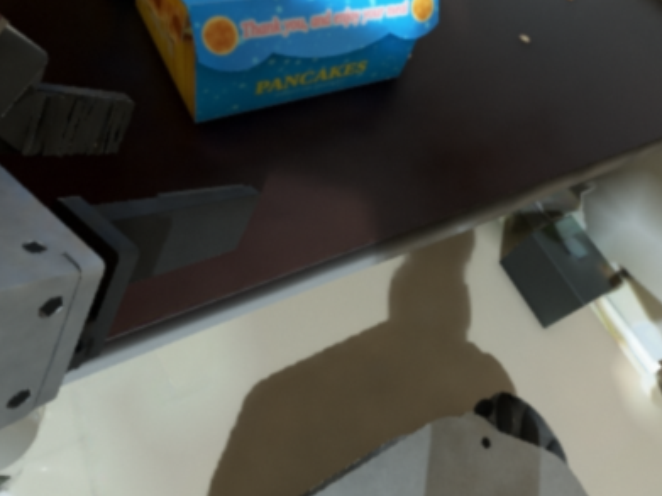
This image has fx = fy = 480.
**Question:** depth check: the dark box located at (564, 273) beyond pixel (61, 132)?
**Answer:** yes

**Question:** Now determine: pixel (46, 234) or pixel (434, 452), which is farther from the camera?
**Answer:** pixel (434, 452)

**Question:** Pixel (87, 278): more than 20 cm from the lens or not?
**Answer:** no

**Question:** Camera distance of pixel (568, 259)? Report lengths in centimetres.
**Answer:** approx. 100.2 cm

